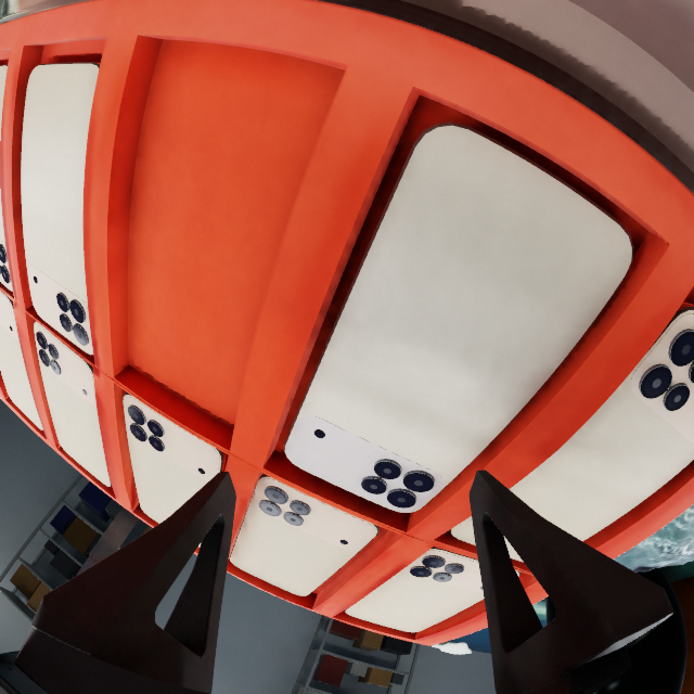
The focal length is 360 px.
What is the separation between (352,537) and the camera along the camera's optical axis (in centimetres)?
20.0

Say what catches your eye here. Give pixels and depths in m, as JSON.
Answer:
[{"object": "phone", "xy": [510, 249], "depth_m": 0.098}]

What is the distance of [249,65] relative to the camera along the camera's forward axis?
94 millimetres

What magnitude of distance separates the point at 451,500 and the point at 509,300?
97 mm

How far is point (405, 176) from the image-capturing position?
0.096 m

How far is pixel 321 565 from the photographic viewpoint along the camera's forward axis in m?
0.230

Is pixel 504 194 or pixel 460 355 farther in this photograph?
pixel 460 355

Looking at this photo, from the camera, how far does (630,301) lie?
8.7 centimetres

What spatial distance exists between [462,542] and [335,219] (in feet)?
0.595

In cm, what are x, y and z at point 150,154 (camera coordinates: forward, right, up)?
(11.9, -8.1, 8.0)

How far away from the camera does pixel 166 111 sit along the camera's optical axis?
108mm

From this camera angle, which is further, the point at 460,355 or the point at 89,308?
the point at 89,308

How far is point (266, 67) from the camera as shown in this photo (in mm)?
93

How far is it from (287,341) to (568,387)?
10.1 centimetres

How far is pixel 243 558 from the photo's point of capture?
0.262 metres

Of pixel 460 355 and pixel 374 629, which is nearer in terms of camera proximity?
pixel 460 355

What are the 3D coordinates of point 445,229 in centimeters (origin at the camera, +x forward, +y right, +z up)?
(10.0, 2.9, 3.5)

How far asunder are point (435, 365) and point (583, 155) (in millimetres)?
85
